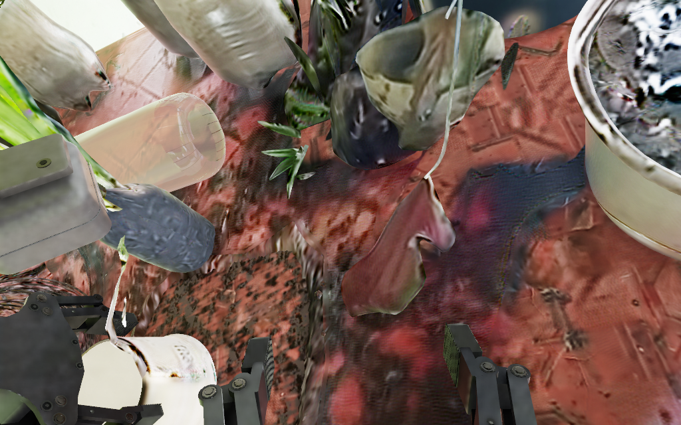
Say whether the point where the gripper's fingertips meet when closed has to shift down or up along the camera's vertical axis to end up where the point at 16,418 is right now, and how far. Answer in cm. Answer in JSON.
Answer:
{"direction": "down", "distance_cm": 5.2}

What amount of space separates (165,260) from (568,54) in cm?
32.6

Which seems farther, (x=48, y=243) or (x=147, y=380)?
(x=147, y=380)

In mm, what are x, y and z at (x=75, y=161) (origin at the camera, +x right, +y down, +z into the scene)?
(-104, -20, 159)

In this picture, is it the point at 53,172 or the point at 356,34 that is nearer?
the point at 53,172

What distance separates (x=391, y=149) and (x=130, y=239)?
0.719 feet

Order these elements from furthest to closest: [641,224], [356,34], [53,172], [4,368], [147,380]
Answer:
[356,34] → [147,380] → [641,224] → [4,368] → [53,172]

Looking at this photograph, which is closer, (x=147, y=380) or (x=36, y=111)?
(x=36, y=111)

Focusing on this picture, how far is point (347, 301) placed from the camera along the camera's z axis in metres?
0.280

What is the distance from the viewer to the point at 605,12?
21.1 centimetres

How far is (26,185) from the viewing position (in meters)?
0.146

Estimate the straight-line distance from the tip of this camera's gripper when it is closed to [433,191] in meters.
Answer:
0.110

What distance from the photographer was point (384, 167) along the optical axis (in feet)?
1.141

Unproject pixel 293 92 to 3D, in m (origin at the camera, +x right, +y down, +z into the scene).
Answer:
(-0.049, -0.126, 0.426)

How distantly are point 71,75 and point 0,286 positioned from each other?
0.920 ft

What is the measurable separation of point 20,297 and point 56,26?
1.089 ft

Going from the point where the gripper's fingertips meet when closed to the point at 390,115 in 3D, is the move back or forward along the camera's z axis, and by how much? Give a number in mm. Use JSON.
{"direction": "forward", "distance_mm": 121}

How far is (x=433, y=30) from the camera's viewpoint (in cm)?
24.4

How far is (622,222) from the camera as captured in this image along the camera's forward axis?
0.803ft

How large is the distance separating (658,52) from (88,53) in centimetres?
60.6

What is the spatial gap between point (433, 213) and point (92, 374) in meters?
0.269

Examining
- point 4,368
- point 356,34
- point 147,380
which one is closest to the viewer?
point 4,368

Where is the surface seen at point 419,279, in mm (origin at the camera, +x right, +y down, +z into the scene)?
(51, 43, 261)

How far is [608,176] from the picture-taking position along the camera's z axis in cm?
22.1

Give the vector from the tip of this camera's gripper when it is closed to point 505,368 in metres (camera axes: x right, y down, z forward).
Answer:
(0.052, 0.002, -0.026)

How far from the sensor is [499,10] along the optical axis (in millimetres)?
321

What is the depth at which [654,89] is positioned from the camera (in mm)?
192
